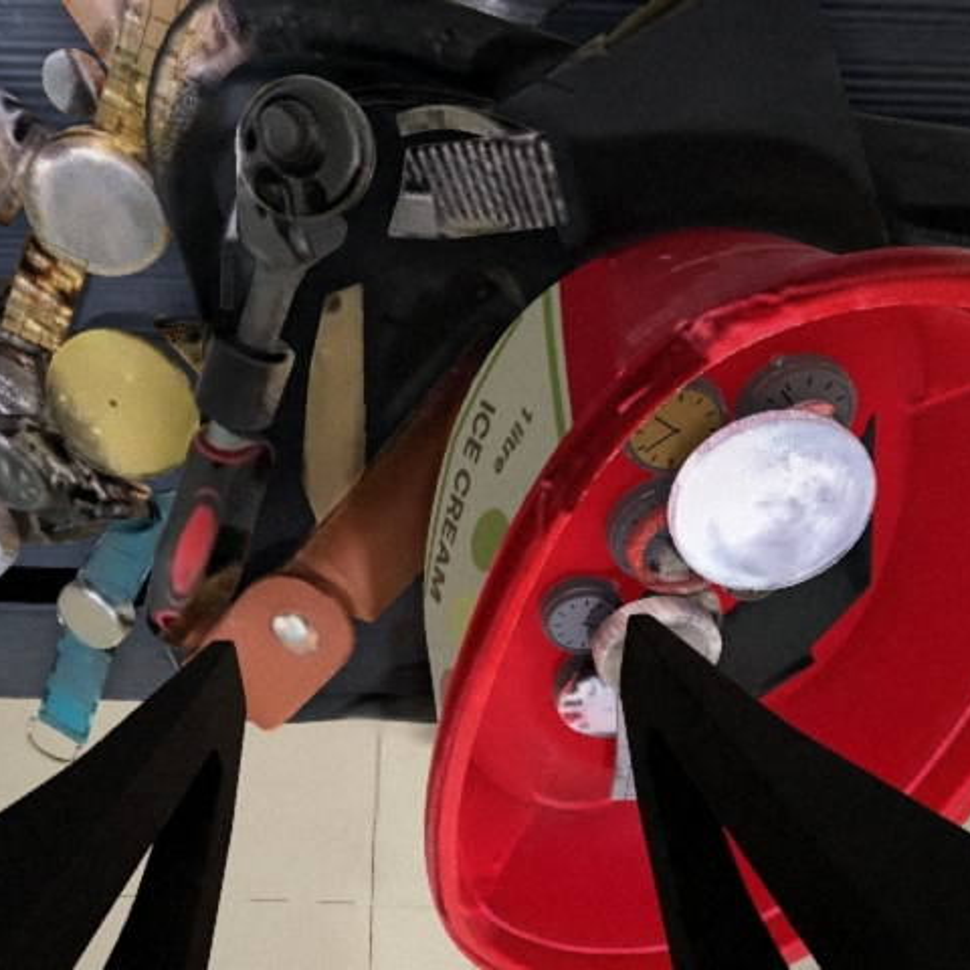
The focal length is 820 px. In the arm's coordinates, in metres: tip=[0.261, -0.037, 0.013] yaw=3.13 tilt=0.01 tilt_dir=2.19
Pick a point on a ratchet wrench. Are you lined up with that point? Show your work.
Ratchet wrench: at (294, 213)
Spot straight below the gripper: (424, 364)
Gap right in the image ≈ -0.025 m
Gap up in the image ≈ 0.043 m
Image right, in the arm's axes = (cos(yaw), sin(yaw)) = (cos(3.13), sin(3.13)) = (-1.000, 0.012)
Image up, in the arm's axes = (-sin(yaw), cos(yaw)) = (-0.012, -1.000)
Move = gap right · image right + gap up · image up = -0.025 · (-1.000, 0.012) + 0.043 · (-0.012, -1.000) = (0.024, -0.043) m
New position = tip + move = (0.261, -0.037) + (0.024, -0.043) = (0.285, -0.080) m
Length of the move = √(0.024² + (-0.043)²) = 0.049 m
Lined up (within 0.02 m)? 0.049 ≥ 0.02, so no
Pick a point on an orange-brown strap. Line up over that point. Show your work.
Orange-brown strap: at (372, 552)
Spot straight below the gripper: (424, 364)
Gap right in the image ≈ -0.015 m
Gap up in the image ≈ -0.053 m
Image right, in the arm's axes = (cos(yaw), sin(yaw)) = (cos(3.13), sin(3.13)) = (-1.000, 0.012)
Image up, in the arm's axes = (-sin(yaw), cos(yaw)) = (-0.012, -1.000)
Move = gap right · image right + gap up · image up = -0.015 · (-1.000, 0.012) + (-0.053) · (-0.012, -1.000) = (0.016, 0.053) m
New position = tip + move = (0.261, -0.037) + (0.016, 0.053) = (0.277, 0.016) m
Length of the move = √(0.016² + 0.053²) = 0.055 m
Lined up to begin with (within 0.02 m)? 0.055 ≥ 0.02, so no
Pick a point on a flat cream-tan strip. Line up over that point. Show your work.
Flat cream-tan strip: at (340, 354)
Spot straight below the gripper: (424, 364)
Gap right in the image ≈ -0.020 m
Gap up in the image ≈ 0.005 m
Image right, in the arm's axes = (cos(yaw), sin(yaw)) = (cos(3.13), sin(3.13)) = (-1.000, 0.012)
Image up, in the arm's axes = (-sin(yaw), cos(yaw)) = (-0.012, -1.000)
Move = gap right · image right + gap up · image up = -0.020 · (-1.000, 0.012) + 0.005 · (-0.012, -1.000) = (0.020, -0.005) m
New position = tip + move = (0.261, -0.037) + (0.020, -0.005) = (0.281, -0.042) m
Length of the move = √(0.020² + (-0.005)²) = 0.021 m
Lined up to begin with (within 0.02 m)? 0.021 ≥ 0.02, so no
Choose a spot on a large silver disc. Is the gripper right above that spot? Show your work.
Large silver disc: at (736, 518)
Spot straight below the gripper: (424, 364)
Gap right in the image ≈ 0.070 m
Gap up in the image ≈ -0.025 m
Image right, in the arm's axes = (cos(yaw), sin(yaw)) = (cos(3.13), sin(3.13)) = (-1.000, 0.012)
Image up, in the arm's axes = (-sin(yaw), cos(yaw)) = (-0.012, -1.000)
Move = gap right · image right + gap up · image up = 0.070 · (-1.000, 0.012) + (-0.025) · (-0.012, -1.000) = (-0.070, 0.026) m
New position = tip + move = (0.261, -0.037) + (-0.070, 0.026) = (0.191, -0.011) m
Length of the move = √((-0.070)² + 0.026²) = 0.075 m
Lined up (within 0.02 m)? 0.075 ≥ 0.02, so no
